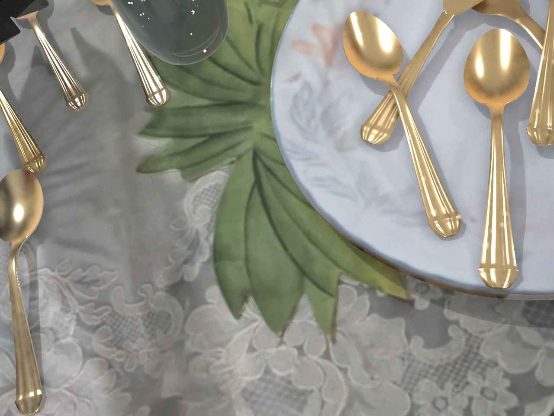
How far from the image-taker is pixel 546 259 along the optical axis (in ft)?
0.87

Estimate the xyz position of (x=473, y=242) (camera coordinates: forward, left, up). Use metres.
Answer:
(0.279, -0.097, -0.017)

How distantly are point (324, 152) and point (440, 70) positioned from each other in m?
0.09

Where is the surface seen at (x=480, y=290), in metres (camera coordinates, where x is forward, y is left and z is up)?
(0.259, -0.094, -0.038)

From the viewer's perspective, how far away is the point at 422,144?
298mm

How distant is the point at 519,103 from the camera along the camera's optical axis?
31.1cm

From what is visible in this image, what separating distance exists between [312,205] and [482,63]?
13.1 cm

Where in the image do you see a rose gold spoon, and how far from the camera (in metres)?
[66,80], 0.399 metres

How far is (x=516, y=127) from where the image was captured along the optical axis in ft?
1.00

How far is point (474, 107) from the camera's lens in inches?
12.49

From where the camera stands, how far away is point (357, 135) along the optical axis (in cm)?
32.4

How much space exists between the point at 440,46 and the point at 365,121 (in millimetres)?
67

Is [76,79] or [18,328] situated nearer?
[18,328]

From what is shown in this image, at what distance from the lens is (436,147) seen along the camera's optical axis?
1.026 feet

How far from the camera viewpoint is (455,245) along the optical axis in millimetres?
279

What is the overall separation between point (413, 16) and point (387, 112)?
3.00 inches

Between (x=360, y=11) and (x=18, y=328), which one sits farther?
(x=360, y=11)

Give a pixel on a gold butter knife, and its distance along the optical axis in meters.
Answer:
(426, 47), 0.326 meters
